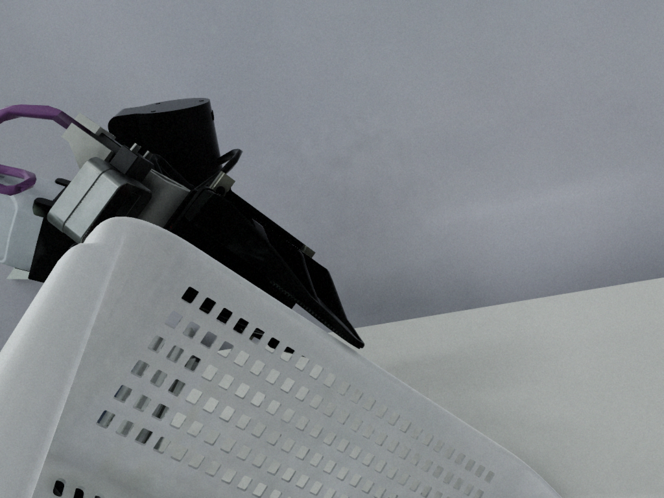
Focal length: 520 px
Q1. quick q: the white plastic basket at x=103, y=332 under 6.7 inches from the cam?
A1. No.

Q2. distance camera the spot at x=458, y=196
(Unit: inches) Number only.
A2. 24.7

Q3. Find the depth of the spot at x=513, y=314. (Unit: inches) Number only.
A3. 23.5

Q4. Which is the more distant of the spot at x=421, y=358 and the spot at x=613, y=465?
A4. spot at x=421, y=358

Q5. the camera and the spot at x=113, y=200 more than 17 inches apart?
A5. No.

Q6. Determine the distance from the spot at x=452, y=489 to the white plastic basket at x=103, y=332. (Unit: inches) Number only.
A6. 9.3

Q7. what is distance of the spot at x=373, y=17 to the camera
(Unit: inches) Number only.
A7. 21.3

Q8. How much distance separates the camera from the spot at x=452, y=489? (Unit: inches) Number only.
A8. 13.2

